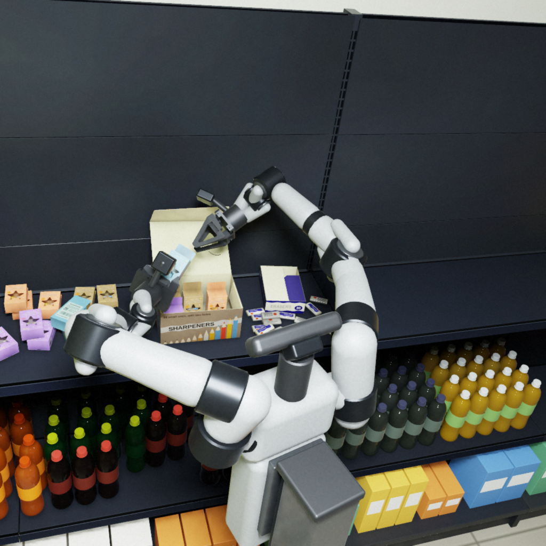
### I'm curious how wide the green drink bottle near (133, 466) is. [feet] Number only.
0.2

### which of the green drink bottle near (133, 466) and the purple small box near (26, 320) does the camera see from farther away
green drink bottle

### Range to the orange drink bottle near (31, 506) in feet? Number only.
5.8

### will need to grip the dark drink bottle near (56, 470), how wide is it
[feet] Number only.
0.2

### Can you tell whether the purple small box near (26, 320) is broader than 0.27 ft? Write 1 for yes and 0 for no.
0

